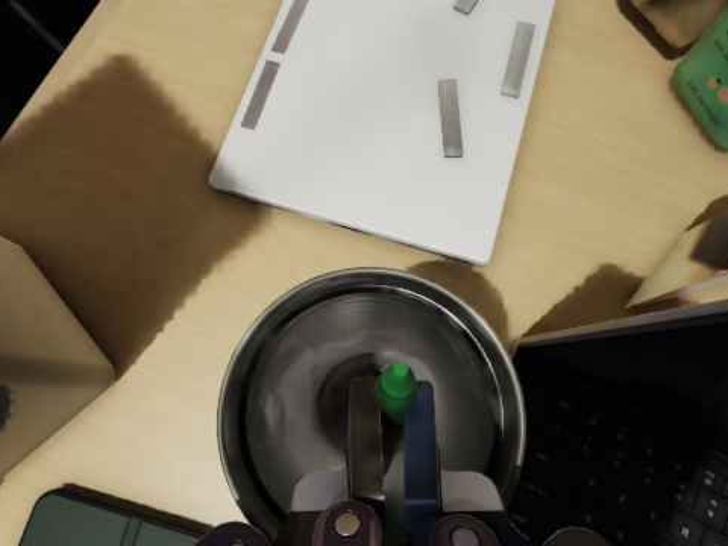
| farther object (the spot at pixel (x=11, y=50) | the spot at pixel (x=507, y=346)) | spot at pixel (x=11, y=50) |
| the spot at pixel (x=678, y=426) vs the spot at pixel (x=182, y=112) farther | spot at pixel (x=182, y=112) |
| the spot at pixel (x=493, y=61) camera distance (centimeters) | 36 |
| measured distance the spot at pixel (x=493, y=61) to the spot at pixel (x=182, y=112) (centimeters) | 23 |
